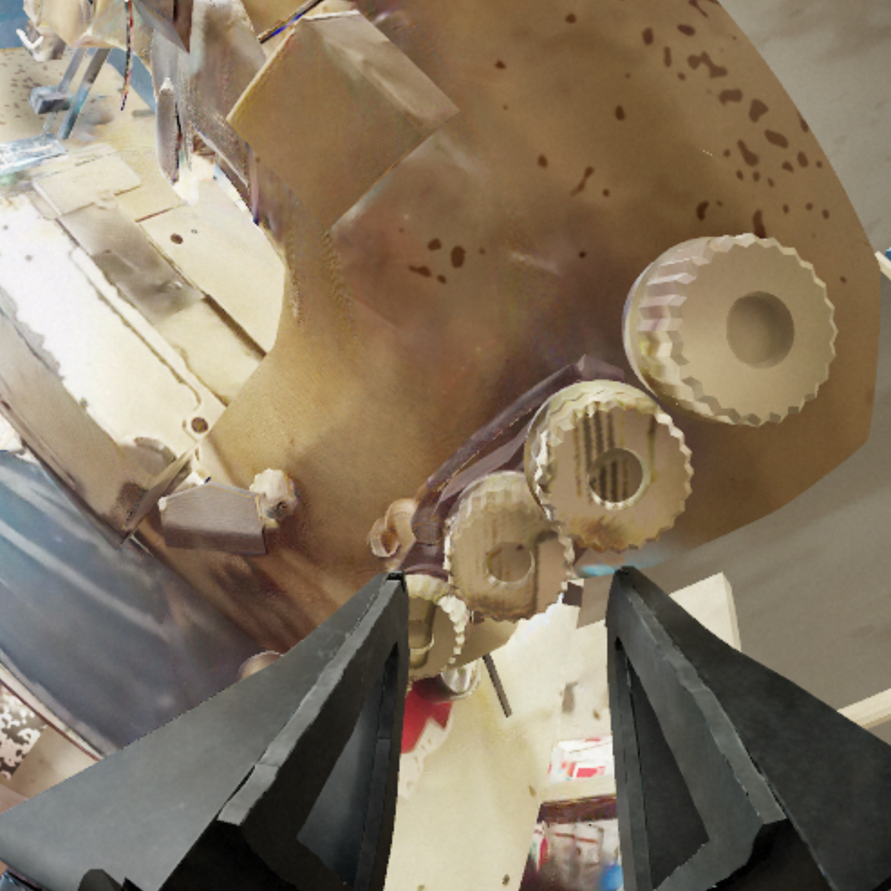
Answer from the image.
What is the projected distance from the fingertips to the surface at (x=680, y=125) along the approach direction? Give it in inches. 1.9 in.
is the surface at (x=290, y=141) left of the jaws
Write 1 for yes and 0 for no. 1
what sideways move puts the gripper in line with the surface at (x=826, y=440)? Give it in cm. My estimate is 9.1 cm to the right.
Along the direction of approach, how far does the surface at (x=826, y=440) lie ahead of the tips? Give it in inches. I'd say 1.6 in.
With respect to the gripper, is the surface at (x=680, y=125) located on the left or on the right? The answer is right.
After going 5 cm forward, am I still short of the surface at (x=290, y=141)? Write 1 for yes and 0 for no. 0
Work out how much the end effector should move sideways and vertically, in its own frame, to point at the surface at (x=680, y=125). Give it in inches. It's 1.5 in to the right and 3.6 in up in the gripper's frame.
